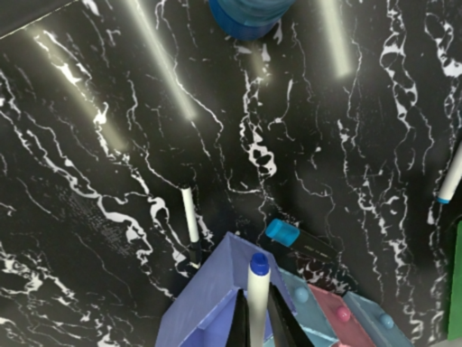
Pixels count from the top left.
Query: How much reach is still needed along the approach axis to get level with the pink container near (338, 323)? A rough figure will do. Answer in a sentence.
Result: Projected onto the approach axis, the distance from the fingertips to the pink container near (338, 323) comes to 0.13 m.
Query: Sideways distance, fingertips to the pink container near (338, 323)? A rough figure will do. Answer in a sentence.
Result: Taken left-right from the claw, the pink container near (338, 323) is located 0.13 m right.
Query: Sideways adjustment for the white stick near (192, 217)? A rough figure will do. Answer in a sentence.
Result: Seen from the wrist camera, the white stick near (192, 217) is offset from the fingertips by 0.05 m left.
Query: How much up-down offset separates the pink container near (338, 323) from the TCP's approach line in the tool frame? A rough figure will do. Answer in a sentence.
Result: Measured in the wrist cam image, the pink container near (338, 323)'s vertical distance from the end effector's aim line is 0.14 m down.
